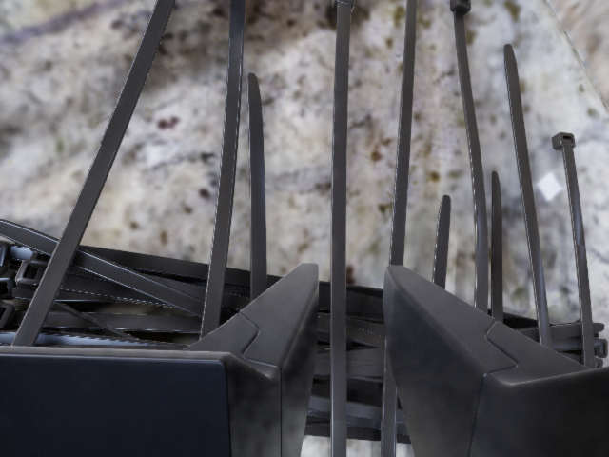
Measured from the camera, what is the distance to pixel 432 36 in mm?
183

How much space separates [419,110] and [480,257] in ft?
0.196

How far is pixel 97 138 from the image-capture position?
14.0 cm

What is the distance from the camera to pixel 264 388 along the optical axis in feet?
0.161

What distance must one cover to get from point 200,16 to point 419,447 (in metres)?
0.142

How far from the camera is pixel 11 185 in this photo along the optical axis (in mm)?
132

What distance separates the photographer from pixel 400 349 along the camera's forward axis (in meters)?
0.091

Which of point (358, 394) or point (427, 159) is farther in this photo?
point (427, 159)

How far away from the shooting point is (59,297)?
12.6 cm

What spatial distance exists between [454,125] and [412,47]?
33 mm

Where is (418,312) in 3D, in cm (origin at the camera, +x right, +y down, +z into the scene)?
(1.9, 1.4, 8.1)

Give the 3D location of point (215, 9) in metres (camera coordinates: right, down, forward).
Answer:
(-0.030, -0.073, 0.158)

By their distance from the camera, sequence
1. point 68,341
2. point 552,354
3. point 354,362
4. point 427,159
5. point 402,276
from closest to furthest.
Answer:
1. point 552,354
2. point 402,276
3. point 68,341
4. point 354,362
5. point 427,159

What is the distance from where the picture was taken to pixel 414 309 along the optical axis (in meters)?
0.083

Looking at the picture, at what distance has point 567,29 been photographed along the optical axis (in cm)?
20.2

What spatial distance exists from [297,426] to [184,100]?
11.0 cm

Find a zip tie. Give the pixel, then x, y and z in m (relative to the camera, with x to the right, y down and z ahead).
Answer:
[336,252], at (0.010, 0.007, 0.141)

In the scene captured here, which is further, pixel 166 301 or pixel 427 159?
pixel 427 159
